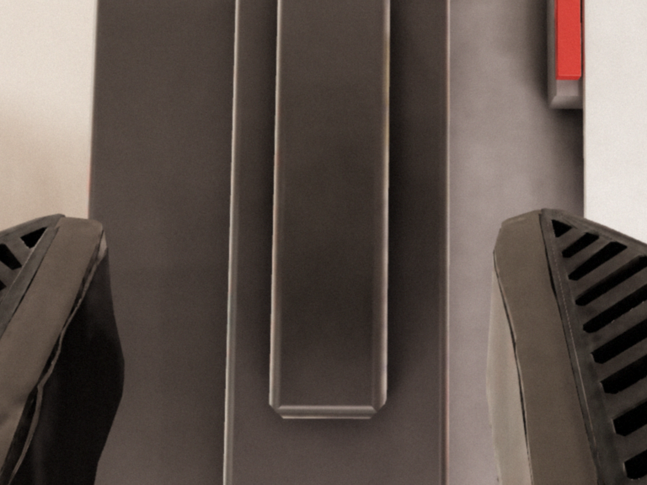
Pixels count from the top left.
How far is the surface at <336, 269> laterally from where the fingertips are? -> Roughly 0.002 m to the right.
Sideways distance, fingertips to the surface at <360, 442>? -> 0.004 m to the right.
What's the along-axis gap between the gripper tips and the surface at <120, 151>? -> The surface at <120, 151> is 0.090 m ahead.
how far is the surface at <120, 151> off the gripper centerline, left or right? -> 0.049 m to the left, more or less.
How far forward must the end effector still travel before its fingertips come level with the surface at <336, 269>? -> I'd say 0.015 m.
